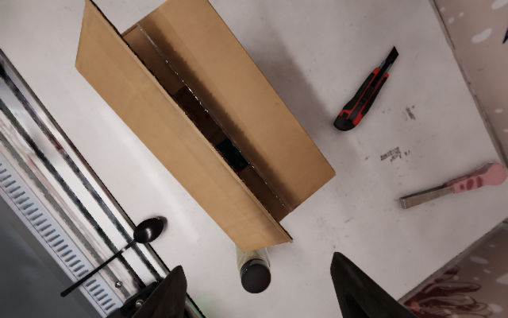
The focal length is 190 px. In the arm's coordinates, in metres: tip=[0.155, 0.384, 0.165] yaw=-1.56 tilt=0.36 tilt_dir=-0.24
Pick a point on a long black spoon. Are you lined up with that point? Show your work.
Long black spoon: at (145, 230)
Going straight down, the gripper lands at: (246, 215)
Offset right in the image ≈ -0.166 m
Offset up in the image ≈ -0.078 m
Image right, in the arm's axes = (cos(yaw), sin(yaw)) = (cos(-1.56), sin(-1.56)) = (0.011, -1.000)
Image up, in the arm's axes = (-sin(yaw), cos(yaw)) = (1.000, 0.011)
Move = offset right × image right + offset up × image up = -0.166 × (0.011, -1.000) + (-0.078) × (1.000, 0.011) = (-0.080, 0.165) m
New position = tip + move = (0.155, 0.384) + (-0.080, 0.165) = (0.075, 0.549) m
Distance to move = √((-0.080)² + 0.165²) = 0.183 m
Lined up (within 0.02 m)? 0.183 ≥ 0.02, so no
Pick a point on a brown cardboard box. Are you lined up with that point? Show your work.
Brown cardboard box: at (127, 60)
Going straight down, the gripper lands at: (246, 215)
Offset right in the image ≈ -0.080 m
Offset up in the image ≈ 0.127 m
Image right, in the arm's axes = (cos(yaw), sin(yaw)) = (cos(-1.56), sin(-1.56)) = (0.011, -1.000)
Image up, in the arm's axes = (-sin(yaw), cos(yaw)) = (1.000, 0.011)
Move = offset right × image right + offset up × image up = -0.080 × (0.011, -1.000) + 0.127 × (1.000, 0.011) = (0.126, 0.081) m
New position = tip + move = (0.155, 0.384) + (0.126, 0.081) = (0.281, 0.465) m
Distance to move = √(0.126² + 0.081²) = 0.150 m
Lined up (within 0.02 m)? 0.150 ≥ 0.02, so no
